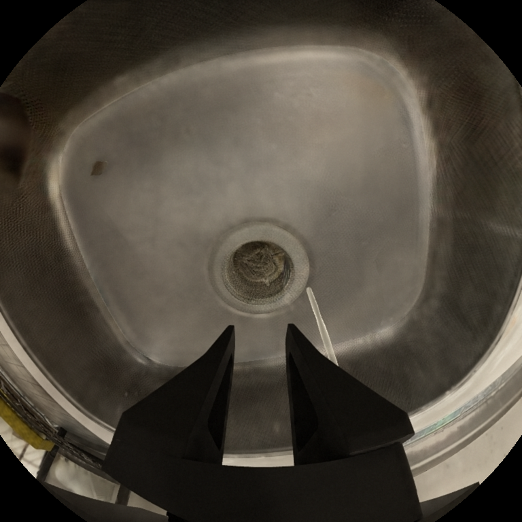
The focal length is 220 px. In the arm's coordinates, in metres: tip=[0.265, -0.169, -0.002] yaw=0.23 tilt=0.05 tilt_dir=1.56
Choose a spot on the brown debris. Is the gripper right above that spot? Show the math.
Brown debris: pixel (251, 259)
Going straight down, the gripper lands at: (259, 261)
Gap right in the picture ≈ -0.007 m
Gap up in the picture ≈ 0.001 m
Picture right, in the arm's axes = (cos(yaw), sin(yaw)) = (cos(0.23), sin(0.23)) = (0.974, 0.228)
Picture up, in the arm's axes = (-sin(yaw), cos(yaw)) = (-0.228, 0.974)
Move = gap right × picture right + gap up × picture up = -0.007 × (0.974, 0.228) + 0.001 × (-0.228, 0.974) = (-0.007, -0.001) m
Target = tip + move = (0.265, -0.169) + (-0.007, -0.001) = (0.258, -0.170) m
Length of the move = √((-0.007)² + (-0.001)²) = 0.007 m
Lined up (within 0.02 m)? 0.007 < 0.02, so yes
